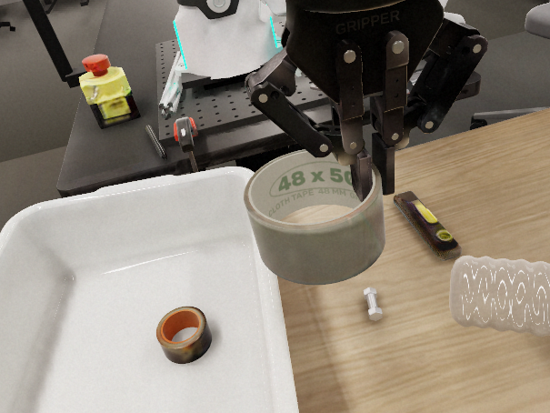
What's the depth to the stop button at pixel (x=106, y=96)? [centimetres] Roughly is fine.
The depth is 74 centimeters.
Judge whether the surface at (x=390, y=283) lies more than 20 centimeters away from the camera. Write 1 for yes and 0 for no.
1
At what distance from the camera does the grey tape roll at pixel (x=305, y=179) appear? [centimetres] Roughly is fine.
Somewhere near 35 centimeters.
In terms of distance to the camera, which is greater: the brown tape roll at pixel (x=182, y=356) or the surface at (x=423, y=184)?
I think the surface at (x=423, y=184).
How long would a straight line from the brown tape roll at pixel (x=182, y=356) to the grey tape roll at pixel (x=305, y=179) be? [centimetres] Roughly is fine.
About 20 centimeters, straight-line.
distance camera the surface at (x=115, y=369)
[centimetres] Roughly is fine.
Close to 45 centimeters.
